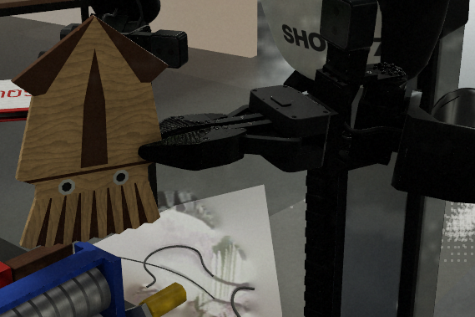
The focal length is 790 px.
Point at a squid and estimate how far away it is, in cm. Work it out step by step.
Pixel: (89, 168)
Endpoints: (24, 133), (159, 127)
Apparent size = √((159 - 24)² + (133 - 127)²) = 135 px
Real size ≈ 11.5 cm
Depth = focal length · real size / apparent size = 790 · 11.5 / 135 = 67.3 cm
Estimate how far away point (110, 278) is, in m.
0.68
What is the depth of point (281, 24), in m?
1.01
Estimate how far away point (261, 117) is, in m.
0.73
